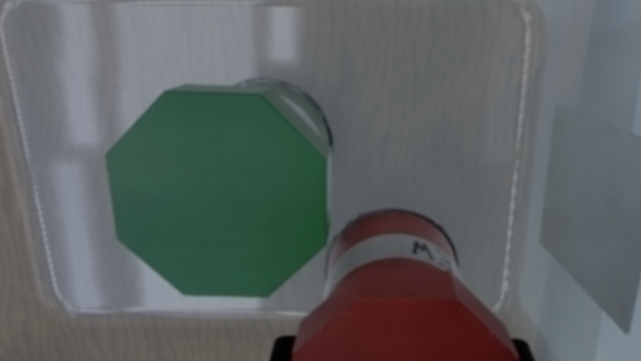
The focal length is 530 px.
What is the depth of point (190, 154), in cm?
14.1
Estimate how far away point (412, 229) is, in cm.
18.7
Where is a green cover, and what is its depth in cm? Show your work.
Pixel: (205, 181)
Edges: (110, 190), (330, 190)
Span in pixels = 330 − 110 = 220 px
Actual span ≈ 6.0 cm
Distance from the camera = focal length × actual span ÷ span in pixels = 530 × 6.0 ÷ 220 = 14.5 cm
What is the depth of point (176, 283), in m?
0.153
